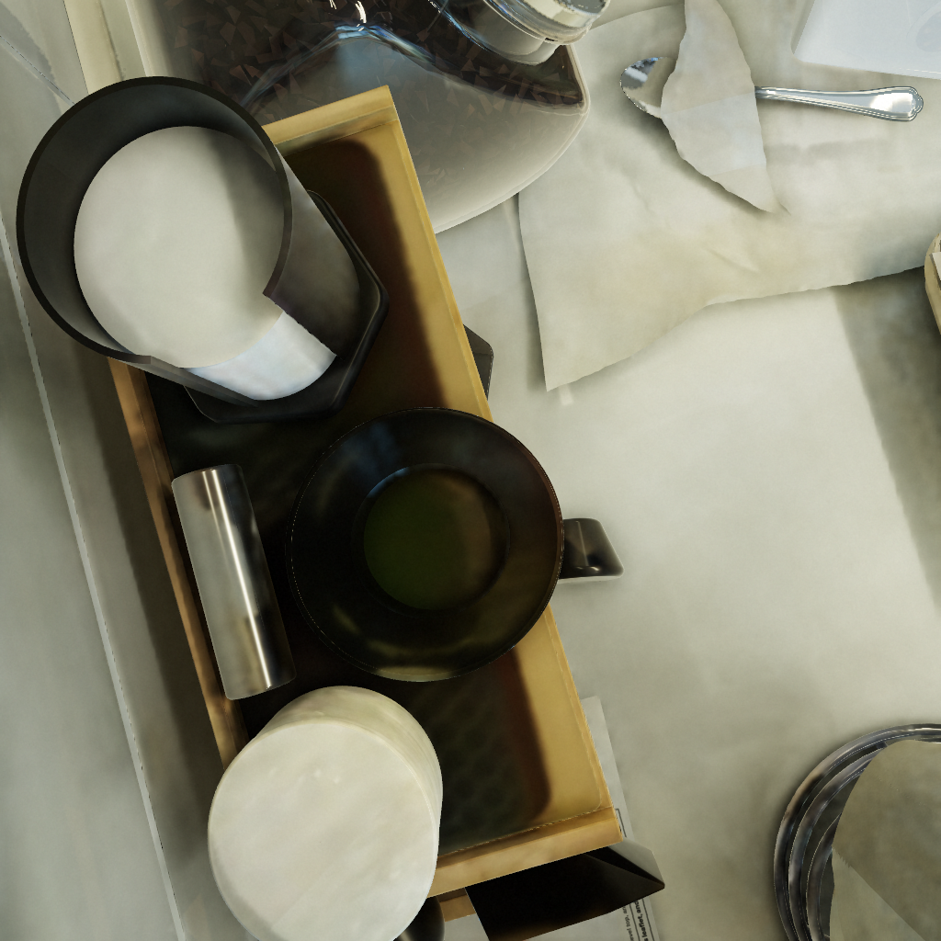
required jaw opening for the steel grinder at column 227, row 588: 2.2 cm
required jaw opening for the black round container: 8.3 cm
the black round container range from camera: 24.5 cm
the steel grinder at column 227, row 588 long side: 7.0 cm
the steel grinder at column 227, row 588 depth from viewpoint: 24.2 cm
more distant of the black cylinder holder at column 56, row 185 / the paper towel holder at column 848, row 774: the paper towel holder
